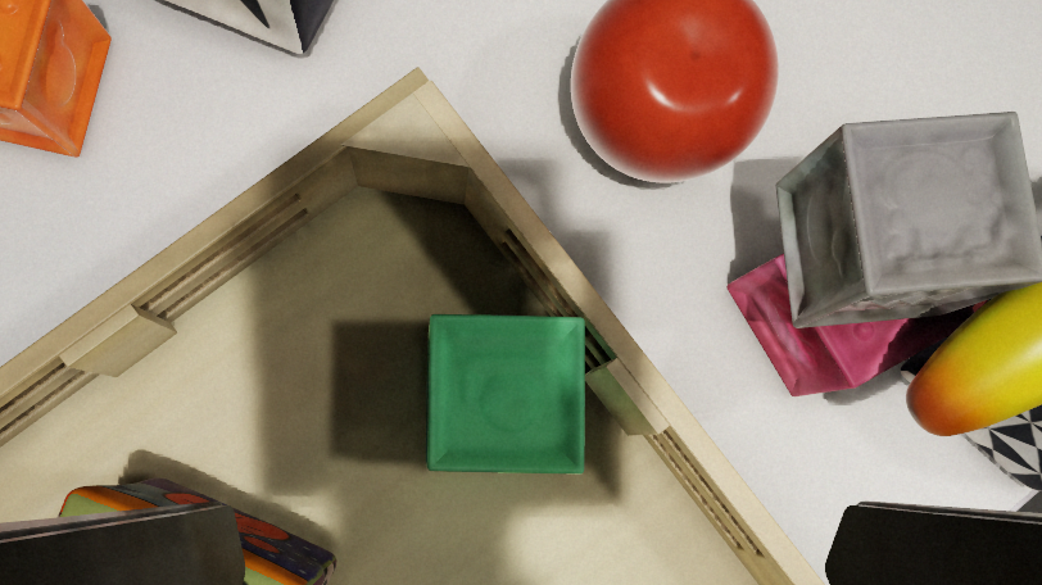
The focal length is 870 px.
A grasp on the green cube near (506,395) requires a jaw opening of about 5 cm.
Between the grey cube near (941,212) and the orange cube near (17,54), the one lying at greater depth is the orange cube.
In this image, the depth of the yellow banana near (984,357) is roughly 26 cm.
